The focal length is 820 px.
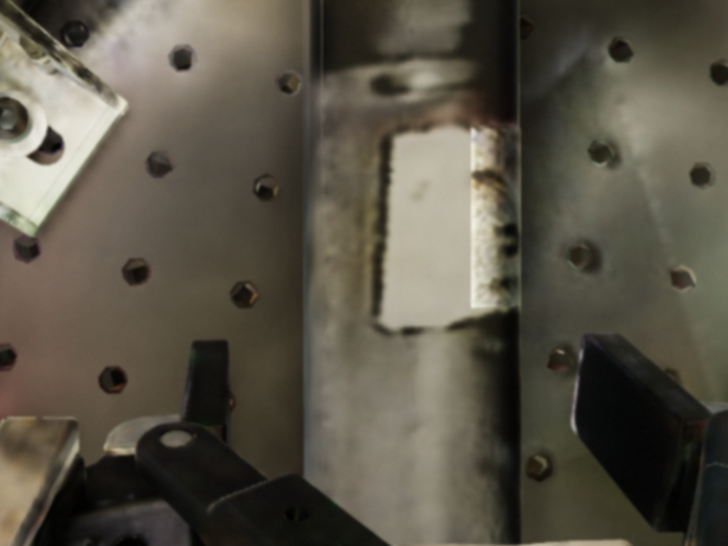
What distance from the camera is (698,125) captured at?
0.209 m

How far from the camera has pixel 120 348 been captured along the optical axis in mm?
183

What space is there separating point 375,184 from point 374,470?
2.25 inches

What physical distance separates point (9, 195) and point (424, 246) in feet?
0.306

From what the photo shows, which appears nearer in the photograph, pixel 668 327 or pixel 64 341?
pixel 64 341

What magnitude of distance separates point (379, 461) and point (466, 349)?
28 millimetres

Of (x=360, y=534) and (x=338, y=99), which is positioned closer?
(x=360, y=534)

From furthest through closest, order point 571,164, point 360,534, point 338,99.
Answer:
point 571,164 → point 338,99 → point 360,534

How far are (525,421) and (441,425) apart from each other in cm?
3.9

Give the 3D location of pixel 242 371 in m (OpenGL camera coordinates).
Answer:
(-0.028, -0.023, -0.187)

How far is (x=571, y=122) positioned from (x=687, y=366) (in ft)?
0.211

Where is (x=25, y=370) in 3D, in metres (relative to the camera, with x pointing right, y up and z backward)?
(-0.077, -0.022, -0.179)

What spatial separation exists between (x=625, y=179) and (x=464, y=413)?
7.6cm

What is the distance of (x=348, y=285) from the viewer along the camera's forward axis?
16.5 centimetres

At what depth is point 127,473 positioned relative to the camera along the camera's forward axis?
0.381ft

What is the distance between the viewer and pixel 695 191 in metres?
0.208

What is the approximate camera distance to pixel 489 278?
169 mm

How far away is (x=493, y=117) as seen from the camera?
0.562 feet

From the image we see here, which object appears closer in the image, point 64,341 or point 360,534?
point 360,534

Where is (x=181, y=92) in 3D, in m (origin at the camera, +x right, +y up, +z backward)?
(-0.043, 0.042, -0.188)

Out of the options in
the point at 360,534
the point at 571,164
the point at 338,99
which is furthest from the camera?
the point at 571,164

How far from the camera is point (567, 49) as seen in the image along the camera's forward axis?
0.204 metres

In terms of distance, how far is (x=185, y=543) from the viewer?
11.5cm
